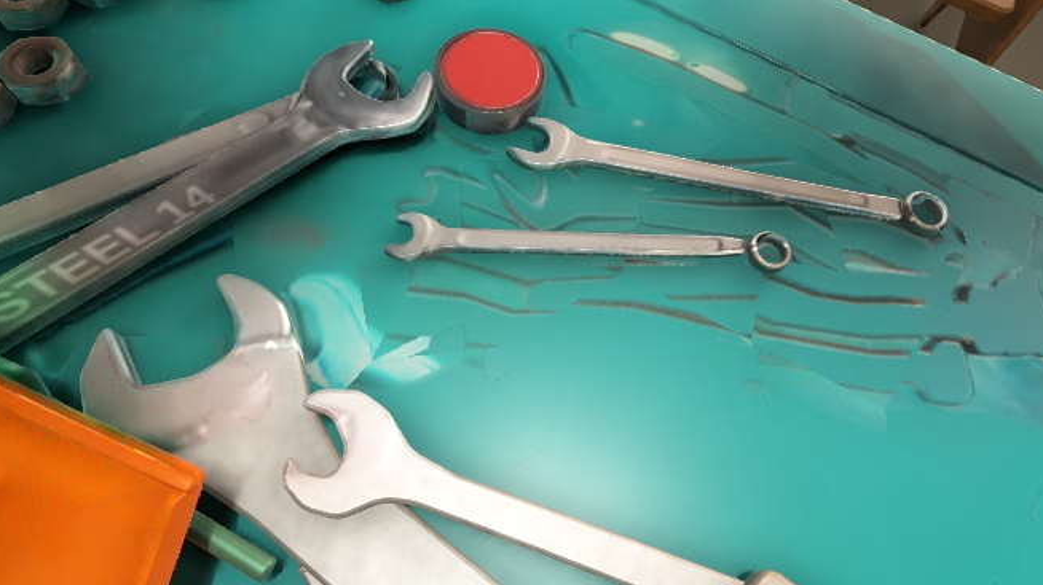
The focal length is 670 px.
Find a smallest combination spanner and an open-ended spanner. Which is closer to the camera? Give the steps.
Smallest combination spanner: at (469, 239), depth ≈ 18.1 cm
Open-ended spanner: at (362, 432), depth ≈ 14.7 cm
Depths: 14.7 < 18.1
Closer: open-ended spanner
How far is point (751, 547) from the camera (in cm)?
16.0
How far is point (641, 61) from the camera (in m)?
0.23
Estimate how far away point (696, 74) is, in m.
0.23
